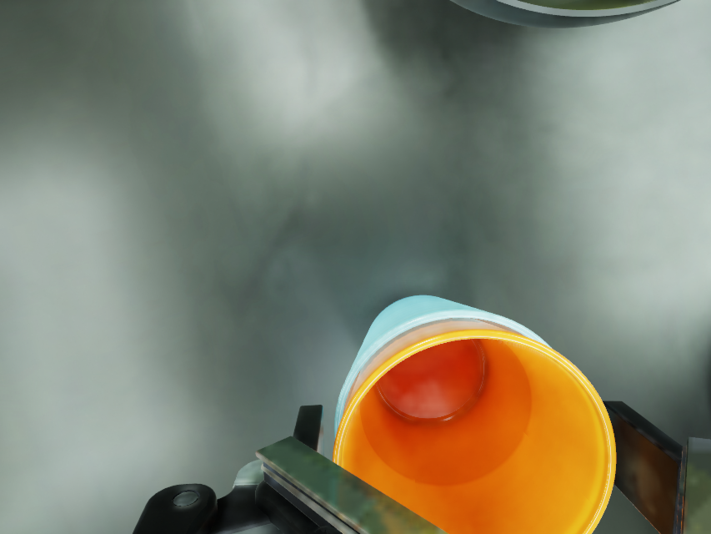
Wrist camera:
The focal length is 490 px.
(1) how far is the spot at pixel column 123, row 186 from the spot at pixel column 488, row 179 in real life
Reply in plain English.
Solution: Straight line: 16.8 cm.
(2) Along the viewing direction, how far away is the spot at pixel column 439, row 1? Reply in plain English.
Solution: About 21.6 cm.
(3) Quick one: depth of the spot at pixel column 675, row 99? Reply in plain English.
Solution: Looks like 22.3 cm.
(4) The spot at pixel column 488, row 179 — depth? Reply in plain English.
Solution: That's 22.7 cm.
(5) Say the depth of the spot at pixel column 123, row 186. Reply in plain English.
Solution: About 22.6 cm from the camera.
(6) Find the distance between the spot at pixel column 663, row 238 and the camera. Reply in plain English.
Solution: That's 23.1 cm.
